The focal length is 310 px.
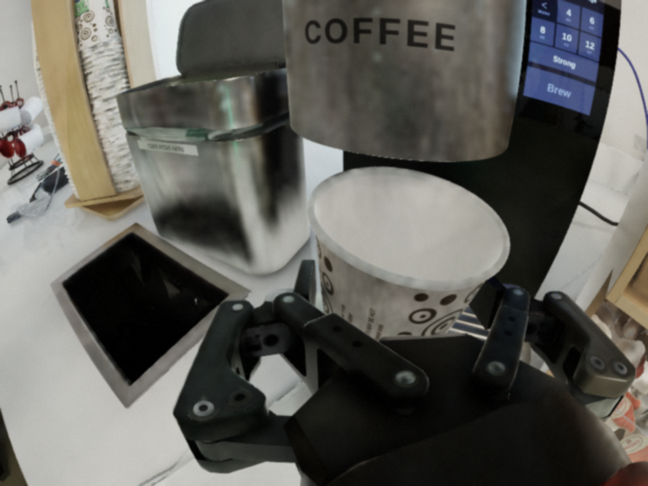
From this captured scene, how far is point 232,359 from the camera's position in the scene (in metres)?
0.08

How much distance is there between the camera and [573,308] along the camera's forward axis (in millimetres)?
94

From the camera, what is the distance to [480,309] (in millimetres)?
132

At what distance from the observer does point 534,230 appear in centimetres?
20.8

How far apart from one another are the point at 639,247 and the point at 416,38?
0.535 feet

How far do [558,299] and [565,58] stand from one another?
15.7 centimetres

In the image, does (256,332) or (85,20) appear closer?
(256,332)

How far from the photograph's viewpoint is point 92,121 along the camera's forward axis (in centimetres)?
38.7

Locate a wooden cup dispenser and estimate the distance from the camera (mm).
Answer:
(78, 151), 411 mm

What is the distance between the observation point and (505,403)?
0.206ft

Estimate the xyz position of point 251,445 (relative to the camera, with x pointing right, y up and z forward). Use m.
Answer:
(-0.018, -0.050, 0.063)

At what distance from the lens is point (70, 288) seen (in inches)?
14.16

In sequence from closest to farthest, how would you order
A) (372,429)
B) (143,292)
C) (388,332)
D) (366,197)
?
(372,429), (388,332), (366,197), (143,292)

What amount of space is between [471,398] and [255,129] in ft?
0.84

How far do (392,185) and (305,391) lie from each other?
179mm

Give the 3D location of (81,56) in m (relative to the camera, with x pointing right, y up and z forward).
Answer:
(-0.398, 0.307, 0.326)

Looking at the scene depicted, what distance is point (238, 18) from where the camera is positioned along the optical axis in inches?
12.01

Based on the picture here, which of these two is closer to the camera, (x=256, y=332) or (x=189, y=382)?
(x=189, y=382)
